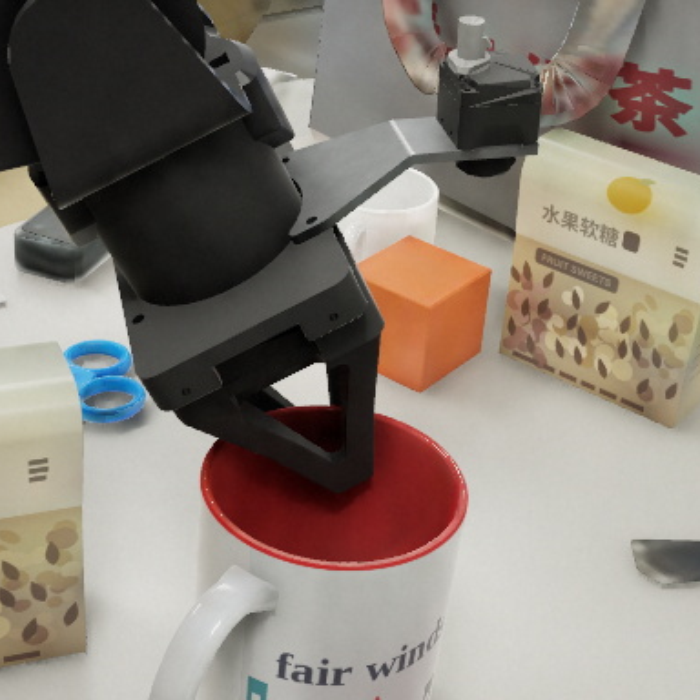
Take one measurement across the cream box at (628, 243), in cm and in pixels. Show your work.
Physical size ~ 11.6 cm
Edges: (579, 387), (657, 160)
Apparent size = sqrt((657 - 579)**2 + (387 - 160)**2) = 240 px
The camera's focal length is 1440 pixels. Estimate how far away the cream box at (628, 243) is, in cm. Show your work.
Depth = focal length * physical size / apparent size = 1440 * 11.6 / 240 = 69.6 cm
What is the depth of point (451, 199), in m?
0.83
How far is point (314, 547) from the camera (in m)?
0.50
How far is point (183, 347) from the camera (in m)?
0.39
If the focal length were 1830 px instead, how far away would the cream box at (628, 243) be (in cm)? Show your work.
Depth = focal length * physical size / apparent size = 1830 * 11.6 / 240 = 88.5 cm
